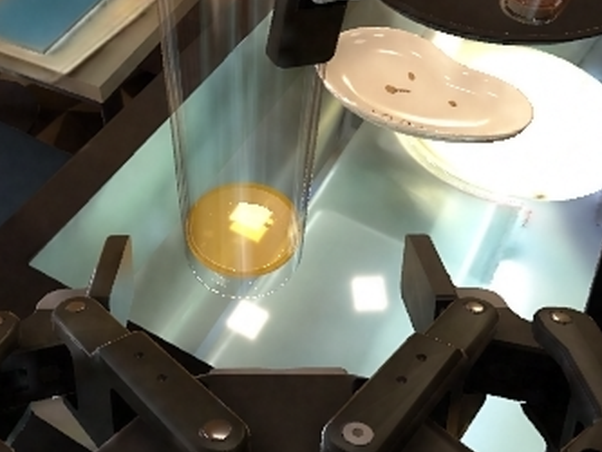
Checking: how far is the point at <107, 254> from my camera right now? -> 188 millimeters.
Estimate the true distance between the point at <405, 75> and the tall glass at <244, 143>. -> 427 millimeters.
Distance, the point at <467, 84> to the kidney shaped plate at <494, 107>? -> 35 millimeters.
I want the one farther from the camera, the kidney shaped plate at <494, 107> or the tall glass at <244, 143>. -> The kidney shaped plate.
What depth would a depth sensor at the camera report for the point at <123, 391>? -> 135 millimeters.
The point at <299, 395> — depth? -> 141 millimeters.
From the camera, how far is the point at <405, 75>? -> 630 millimeters.
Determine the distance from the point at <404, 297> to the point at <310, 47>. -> 81 millimeters.
